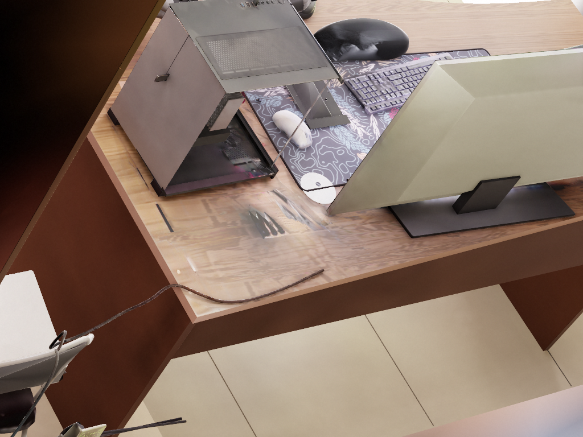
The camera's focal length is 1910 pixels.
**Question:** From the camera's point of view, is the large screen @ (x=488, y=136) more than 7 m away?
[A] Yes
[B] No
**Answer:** [B] No

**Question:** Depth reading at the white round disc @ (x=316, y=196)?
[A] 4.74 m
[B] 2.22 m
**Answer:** [A] 4.74 m

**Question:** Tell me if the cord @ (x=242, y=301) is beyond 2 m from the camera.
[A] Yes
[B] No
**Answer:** [A] Yes

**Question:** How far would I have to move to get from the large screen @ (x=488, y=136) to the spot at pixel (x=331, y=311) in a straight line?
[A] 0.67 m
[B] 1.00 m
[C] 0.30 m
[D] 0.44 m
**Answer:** [A] 0.67 m

